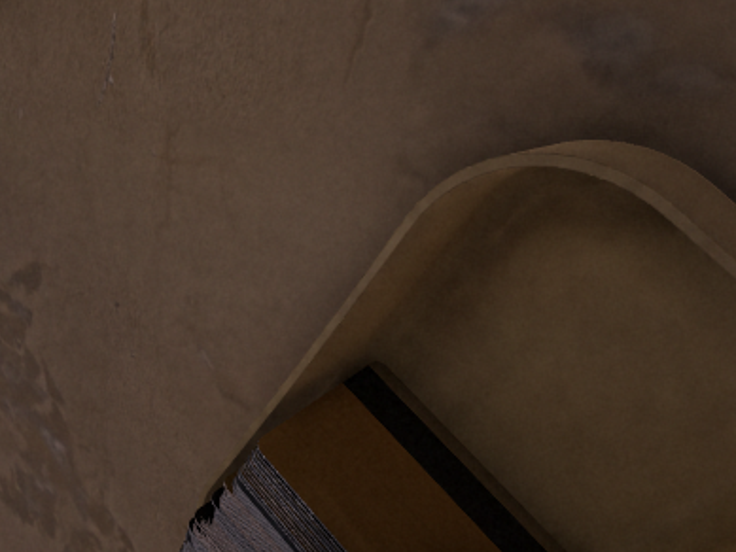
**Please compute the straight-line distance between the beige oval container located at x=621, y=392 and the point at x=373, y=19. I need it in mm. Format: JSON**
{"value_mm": 118}

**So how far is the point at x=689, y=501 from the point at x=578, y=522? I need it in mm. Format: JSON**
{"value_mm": 31}

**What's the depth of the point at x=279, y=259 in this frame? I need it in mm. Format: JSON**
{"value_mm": 236}

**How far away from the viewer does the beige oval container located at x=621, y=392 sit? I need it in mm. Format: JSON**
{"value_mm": 177}

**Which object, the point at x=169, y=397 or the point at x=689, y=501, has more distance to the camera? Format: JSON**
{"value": "point at x=169, y=397"}

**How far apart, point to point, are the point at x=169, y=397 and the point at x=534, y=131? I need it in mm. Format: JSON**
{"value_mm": 187}

